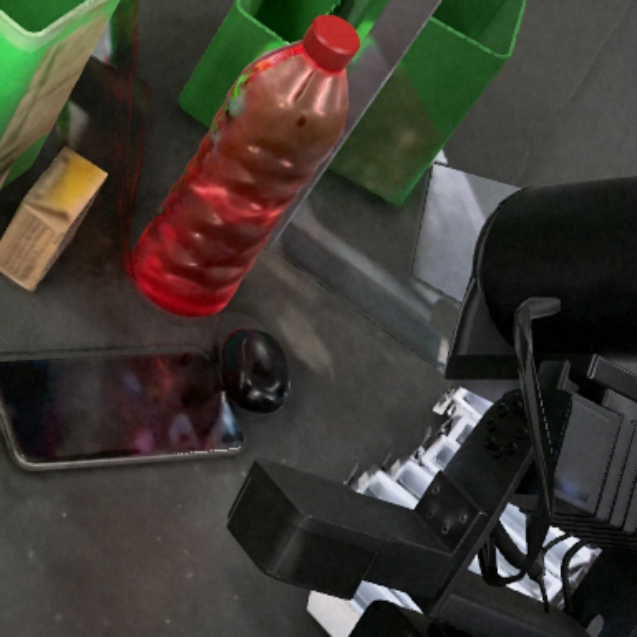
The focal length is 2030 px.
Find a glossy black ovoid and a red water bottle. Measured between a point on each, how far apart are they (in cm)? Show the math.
Glossy black ovoid: at (257, 379), depth ≈ 137.4 cm
Red water bottle: at (264, 130), depth ≈ 127.9 cm
Difference across the image ≈ 16.0 cm
Depth difference = 137.4 - 127.9 = 9.5 cm
Straight-line distance = sqrt(difference across the image^2 + depth difference^2) = sqrt(16.0^2 + 9.5^2) = 18.6 cm
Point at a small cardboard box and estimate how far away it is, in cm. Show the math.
Position in the image: (42, 204)
Opposite edges: (8, 278), (86, 159)
Apparent span = sqrt((86 - 8)^2 + (278 - 159)^2) = 142 px
Physical span ≈ 9.6 cm
Distance from the camera = focal length * physical span / apparent span = 2030 * 9.6 / 142 = 137.2 cm
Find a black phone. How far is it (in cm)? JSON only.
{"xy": [125, 413], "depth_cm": 133.2}
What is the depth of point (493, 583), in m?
0.773
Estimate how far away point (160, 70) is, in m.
1.573
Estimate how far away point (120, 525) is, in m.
1.288
